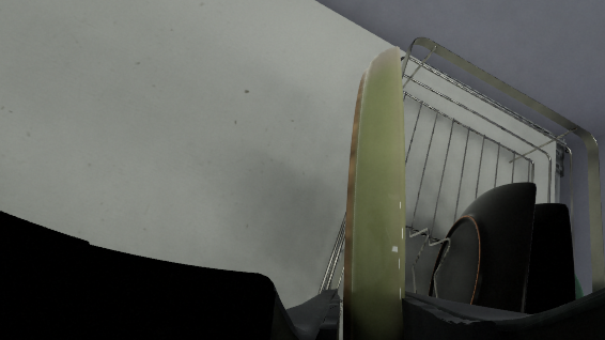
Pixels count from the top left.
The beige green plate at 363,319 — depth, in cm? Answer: 7.2 centimetres
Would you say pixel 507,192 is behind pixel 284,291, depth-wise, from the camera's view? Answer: No
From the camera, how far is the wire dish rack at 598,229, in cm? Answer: 33.9 centimetres
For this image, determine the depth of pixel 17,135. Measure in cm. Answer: 34.2 centimetres
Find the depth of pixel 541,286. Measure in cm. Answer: 21.4 centimetres
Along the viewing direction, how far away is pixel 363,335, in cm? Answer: 7.2 centimetres
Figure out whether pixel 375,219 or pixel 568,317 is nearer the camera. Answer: Pixel 568,317
